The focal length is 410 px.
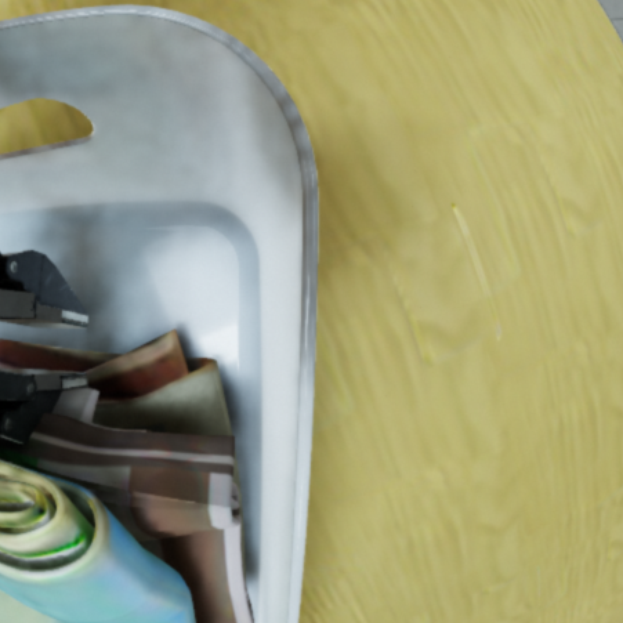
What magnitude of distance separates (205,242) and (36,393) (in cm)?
9.1

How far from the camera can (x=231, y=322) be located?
170 mm

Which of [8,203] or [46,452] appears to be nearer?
[46,452]

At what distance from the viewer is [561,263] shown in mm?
180

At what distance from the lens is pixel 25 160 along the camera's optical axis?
10.2 centimetres

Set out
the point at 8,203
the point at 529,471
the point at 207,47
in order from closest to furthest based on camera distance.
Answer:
the point at 207,47 < the point at 8,203 < the point at 529,471

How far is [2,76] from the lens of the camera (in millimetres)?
57

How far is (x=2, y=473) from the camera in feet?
0.26

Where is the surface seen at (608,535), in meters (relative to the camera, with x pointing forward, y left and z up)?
(0.200, -0.208, -0.149)

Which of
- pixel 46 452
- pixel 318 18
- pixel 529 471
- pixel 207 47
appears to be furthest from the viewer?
pixel 529 471

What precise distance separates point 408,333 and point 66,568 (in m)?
0.15

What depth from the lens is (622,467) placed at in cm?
19.5

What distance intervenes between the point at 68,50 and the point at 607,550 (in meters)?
0.36

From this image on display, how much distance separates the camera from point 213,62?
0.195ft

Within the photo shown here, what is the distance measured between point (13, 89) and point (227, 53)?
5.3 centimetres

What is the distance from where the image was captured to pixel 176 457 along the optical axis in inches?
4.36

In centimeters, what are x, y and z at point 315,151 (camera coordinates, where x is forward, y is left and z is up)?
(16.8, -0.3, 6.9)

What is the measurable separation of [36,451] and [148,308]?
82 mm

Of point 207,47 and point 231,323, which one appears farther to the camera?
point 231,323

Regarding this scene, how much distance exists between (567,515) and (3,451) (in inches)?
11.11

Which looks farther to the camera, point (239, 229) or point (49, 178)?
point (239, 229)

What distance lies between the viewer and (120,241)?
16.4 cm

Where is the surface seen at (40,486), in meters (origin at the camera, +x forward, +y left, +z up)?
(0.081, 0.068, -0.045)
